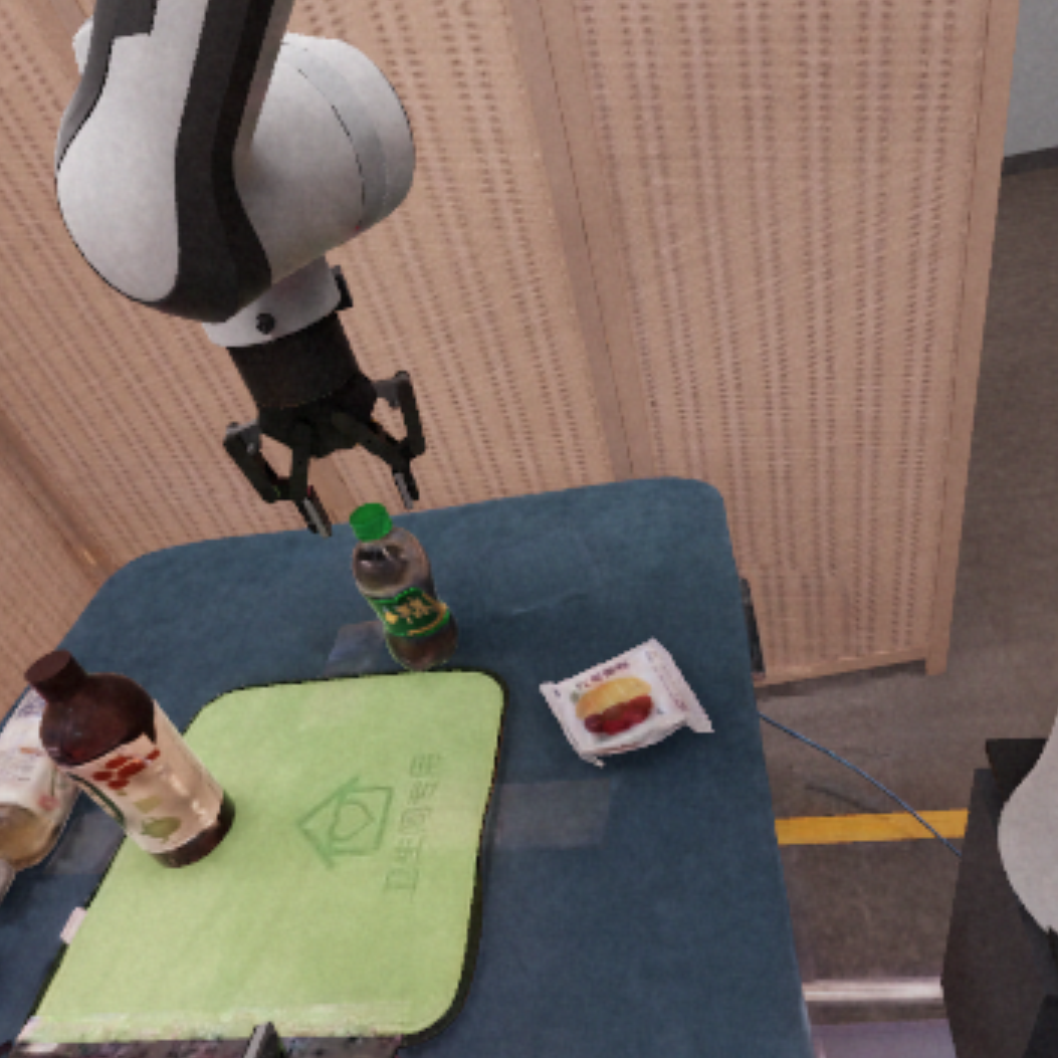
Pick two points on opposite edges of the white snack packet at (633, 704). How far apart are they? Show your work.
True size ≈ 9.9 cm
Opposite edges: (567, 732), (687, 683)
Apparent size = √((687 - 567)² + (732 - 683)²) = 130 px
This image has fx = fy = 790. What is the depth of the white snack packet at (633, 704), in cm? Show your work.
Distance from the camera = focal length × true size / apparent size = 790 × 9.9 / 130 = 60.2 cm
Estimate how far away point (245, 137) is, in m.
0.32
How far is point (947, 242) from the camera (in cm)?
99.1
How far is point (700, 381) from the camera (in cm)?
109.2
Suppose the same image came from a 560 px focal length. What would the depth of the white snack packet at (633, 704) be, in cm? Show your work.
Distance from the camera = focal length × true size / apparent size = 560 × 9.9 / 130 = 42.6 cm
